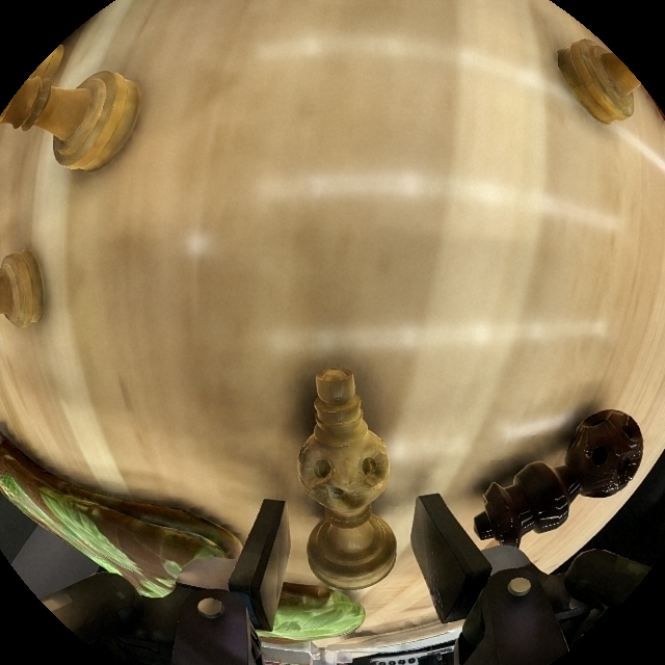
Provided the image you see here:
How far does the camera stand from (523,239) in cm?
5.1

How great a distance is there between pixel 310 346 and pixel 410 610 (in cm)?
27.4

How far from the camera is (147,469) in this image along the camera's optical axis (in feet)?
0.262

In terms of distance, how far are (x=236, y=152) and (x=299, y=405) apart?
61 millimetres

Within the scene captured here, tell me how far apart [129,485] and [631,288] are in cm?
21.5

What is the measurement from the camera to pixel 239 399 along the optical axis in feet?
0.217

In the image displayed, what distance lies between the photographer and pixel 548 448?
0.241 feet

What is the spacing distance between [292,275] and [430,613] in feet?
1.113

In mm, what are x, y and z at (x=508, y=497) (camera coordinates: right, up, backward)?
(56, -52, -63)

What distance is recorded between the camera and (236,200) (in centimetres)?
5.0

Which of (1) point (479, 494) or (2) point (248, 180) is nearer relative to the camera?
(2) point (248, 180)

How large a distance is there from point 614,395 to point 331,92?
5.50 inches

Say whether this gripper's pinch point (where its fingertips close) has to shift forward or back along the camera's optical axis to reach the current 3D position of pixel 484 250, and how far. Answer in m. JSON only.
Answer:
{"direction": "back", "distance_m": 0.019}

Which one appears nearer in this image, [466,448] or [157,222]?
[157,222]

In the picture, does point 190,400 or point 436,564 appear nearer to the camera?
point 436,564

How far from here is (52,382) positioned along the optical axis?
6.9 centimetres

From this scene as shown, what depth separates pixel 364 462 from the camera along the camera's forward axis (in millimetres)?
56

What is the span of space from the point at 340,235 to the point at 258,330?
2.7 centimetres

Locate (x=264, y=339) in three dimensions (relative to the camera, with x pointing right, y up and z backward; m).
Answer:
(-0.015, -0.002, -0.060)

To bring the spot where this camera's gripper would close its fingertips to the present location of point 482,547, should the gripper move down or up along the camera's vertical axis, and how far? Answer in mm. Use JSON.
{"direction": "down", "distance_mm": 55}

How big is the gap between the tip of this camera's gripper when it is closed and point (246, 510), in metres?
0.041

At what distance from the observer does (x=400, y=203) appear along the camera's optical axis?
50 millimetres

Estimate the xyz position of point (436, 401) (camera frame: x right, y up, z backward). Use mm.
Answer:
(27, -18, -65)

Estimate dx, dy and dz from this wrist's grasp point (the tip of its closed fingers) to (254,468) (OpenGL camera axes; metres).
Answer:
(-0.031, 0.019, -0.003)

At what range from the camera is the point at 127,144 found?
1.71 inches
